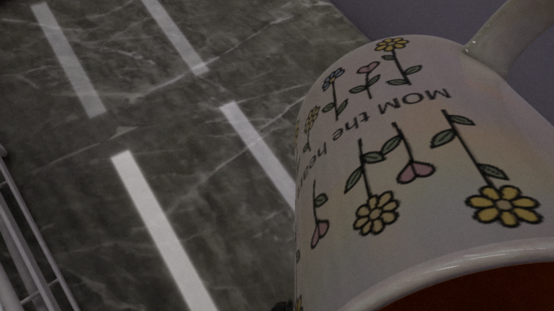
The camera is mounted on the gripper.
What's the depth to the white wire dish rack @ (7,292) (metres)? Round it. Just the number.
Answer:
0.17
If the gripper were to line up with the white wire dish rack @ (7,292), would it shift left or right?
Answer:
left
